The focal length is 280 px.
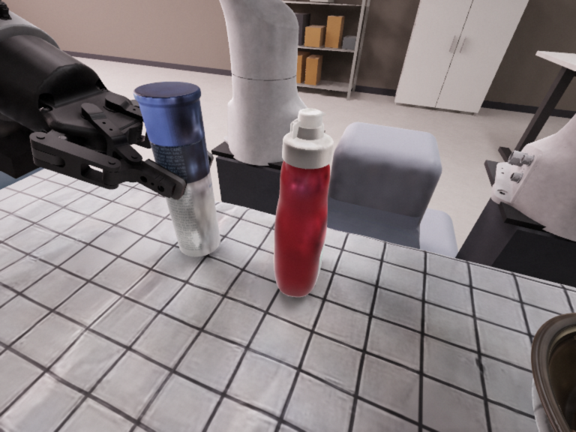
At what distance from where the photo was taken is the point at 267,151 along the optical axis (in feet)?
1.63

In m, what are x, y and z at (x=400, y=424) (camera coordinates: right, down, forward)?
(0.082, 0.152, 0.203)

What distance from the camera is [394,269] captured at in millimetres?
317

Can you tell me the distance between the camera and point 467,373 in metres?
0.23

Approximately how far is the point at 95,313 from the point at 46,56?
0.22 metres

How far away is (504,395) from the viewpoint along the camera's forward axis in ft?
0.72

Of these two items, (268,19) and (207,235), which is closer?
(207,235)

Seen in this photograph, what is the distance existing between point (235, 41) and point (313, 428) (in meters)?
0.47

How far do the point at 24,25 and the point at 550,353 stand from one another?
424mm

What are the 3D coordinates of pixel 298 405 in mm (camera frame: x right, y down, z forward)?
(7, 140, 206)

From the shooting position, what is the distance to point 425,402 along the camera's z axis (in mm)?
215

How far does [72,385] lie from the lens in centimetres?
21.5

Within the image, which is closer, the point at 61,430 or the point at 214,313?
the point at 61,430

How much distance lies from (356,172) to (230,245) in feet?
1.07

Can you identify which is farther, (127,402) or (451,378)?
(451,378)

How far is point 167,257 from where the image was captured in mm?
321

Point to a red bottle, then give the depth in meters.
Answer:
(301, 202), 0.216 meters

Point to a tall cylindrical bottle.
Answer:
[197, 227]

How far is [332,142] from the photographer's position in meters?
0.21
